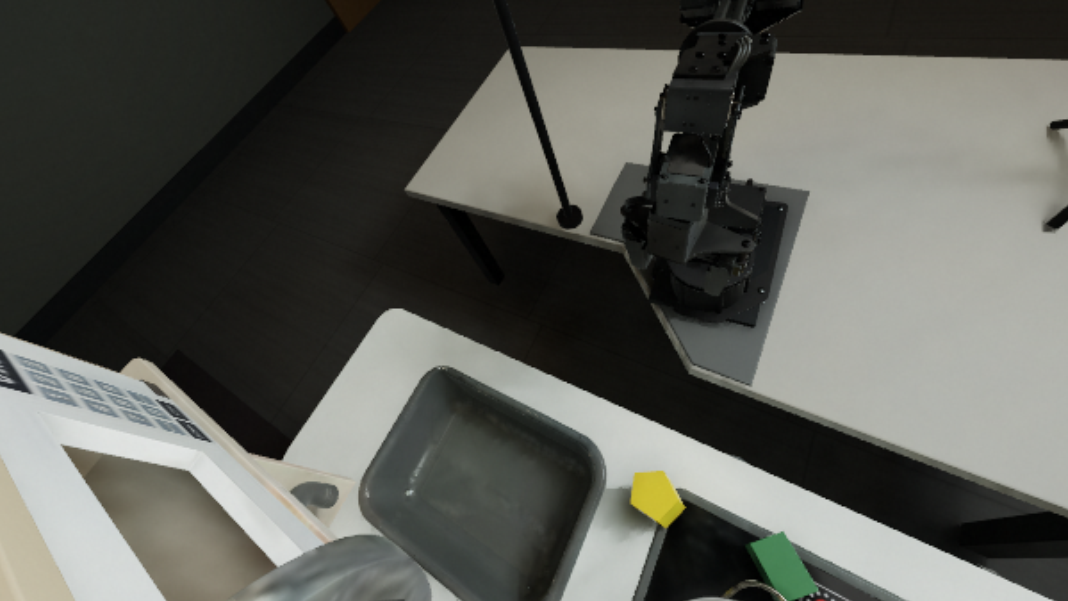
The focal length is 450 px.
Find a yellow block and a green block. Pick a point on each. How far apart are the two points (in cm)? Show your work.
Yellow block: pixel (657, 503), depth ≈ 36.6 cm
Green block: pixel (778, 551), depth ≈ 32.8 cm
Difference across the image ≈ 7.8 cm
Depth difference = 36.6 - 32.8 = 3.8 cm
Total distance = √(difference across the image² + depth difference²) = √(7.8² + 3.8²) = 8.7 cm
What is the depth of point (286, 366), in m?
1.353
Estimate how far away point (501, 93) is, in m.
1.031
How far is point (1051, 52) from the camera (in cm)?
112.0
